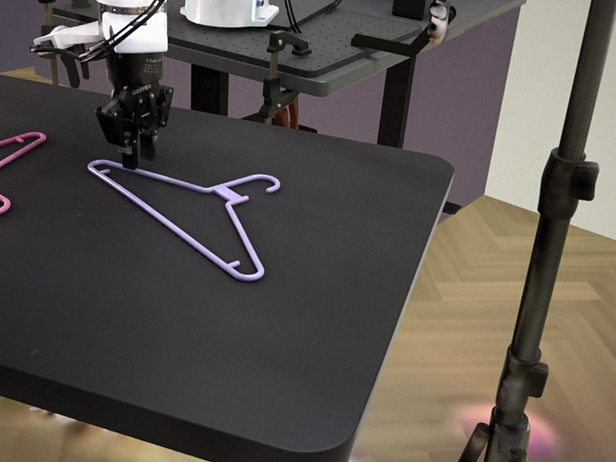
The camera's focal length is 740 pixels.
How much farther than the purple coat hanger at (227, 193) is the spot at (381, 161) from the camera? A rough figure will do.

15 cm.

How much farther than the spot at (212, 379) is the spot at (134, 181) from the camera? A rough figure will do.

35 cm.

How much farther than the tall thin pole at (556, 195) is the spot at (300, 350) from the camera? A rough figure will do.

17 cm.

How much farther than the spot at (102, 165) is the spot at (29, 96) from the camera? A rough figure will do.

23 cm.

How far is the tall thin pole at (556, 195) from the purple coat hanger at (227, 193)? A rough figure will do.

54 cm.

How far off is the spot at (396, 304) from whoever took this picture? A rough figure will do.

81 cm.

